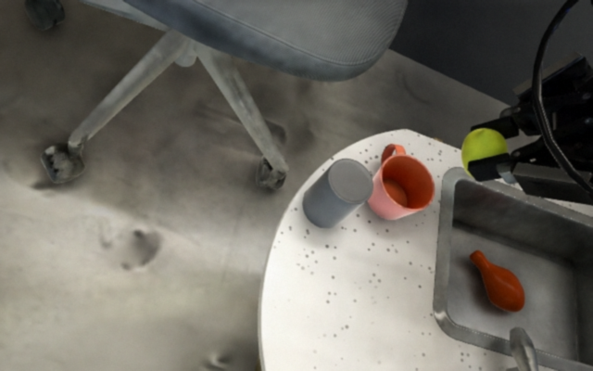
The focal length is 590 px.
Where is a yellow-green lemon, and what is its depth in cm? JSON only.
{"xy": [477, 138], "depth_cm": 49.5}
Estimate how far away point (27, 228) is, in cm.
99.0
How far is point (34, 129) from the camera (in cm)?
106.4
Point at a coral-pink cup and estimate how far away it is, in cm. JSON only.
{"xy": [406, 193], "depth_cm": 58.7}
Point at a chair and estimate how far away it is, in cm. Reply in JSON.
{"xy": [293, 33], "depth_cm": 75.8}
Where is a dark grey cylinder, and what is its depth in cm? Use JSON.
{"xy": [348, 193], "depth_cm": 49.4}
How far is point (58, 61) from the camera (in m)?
1.134
